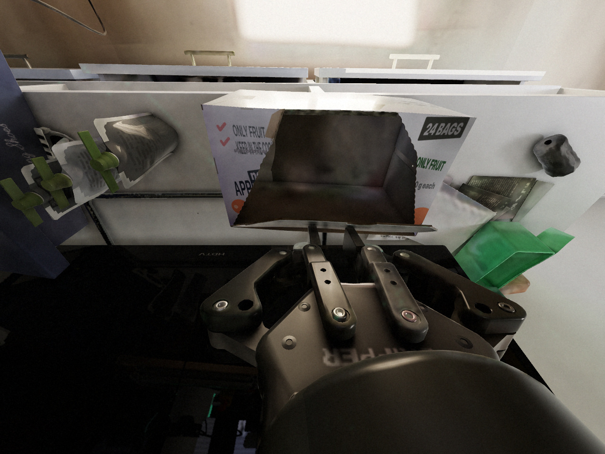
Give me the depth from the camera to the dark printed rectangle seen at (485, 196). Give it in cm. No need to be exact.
37 cm
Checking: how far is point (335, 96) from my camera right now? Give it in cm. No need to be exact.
22 cm
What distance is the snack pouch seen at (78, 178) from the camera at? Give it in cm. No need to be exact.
26 cm
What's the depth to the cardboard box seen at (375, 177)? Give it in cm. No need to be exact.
36 cm
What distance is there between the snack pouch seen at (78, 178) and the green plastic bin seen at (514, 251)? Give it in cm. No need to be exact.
67 cm
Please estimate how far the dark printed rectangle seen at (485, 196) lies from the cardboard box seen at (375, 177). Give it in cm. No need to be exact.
21 cm
